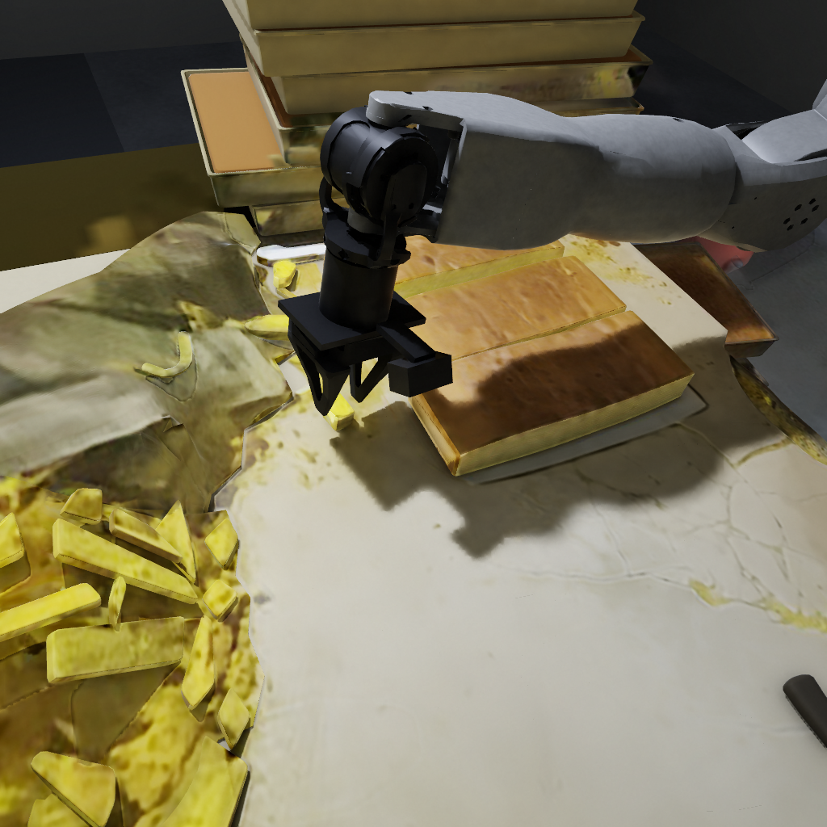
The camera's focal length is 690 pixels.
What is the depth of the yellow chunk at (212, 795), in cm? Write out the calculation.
Actual size ≈ 3.2 cm
Endpoints: (190, 784), (236, 807)
Apparent size = √((236 - 190)² + (807 - 784)²) = 51 px
Distance = focal length · actual size / apparent size = 690 · 3.2 / 51 = 43.3 cm
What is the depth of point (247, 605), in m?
0.519
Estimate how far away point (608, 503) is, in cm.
61.7
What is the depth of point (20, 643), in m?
0.417
